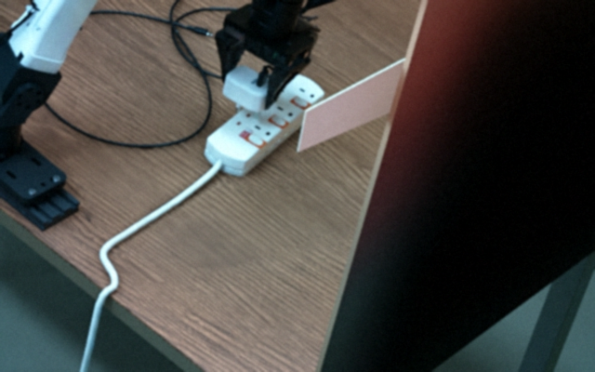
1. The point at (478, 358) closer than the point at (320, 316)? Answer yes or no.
no
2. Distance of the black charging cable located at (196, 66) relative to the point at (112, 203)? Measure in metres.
0.3
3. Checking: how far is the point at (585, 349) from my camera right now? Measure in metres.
3.6
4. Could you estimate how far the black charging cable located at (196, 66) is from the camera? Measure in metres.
2.8
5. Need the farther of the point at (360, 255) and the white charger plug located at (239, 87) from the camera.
white charger plug located at (239, 87)
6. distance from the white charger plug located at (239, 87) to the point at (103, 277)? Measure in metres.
0.3
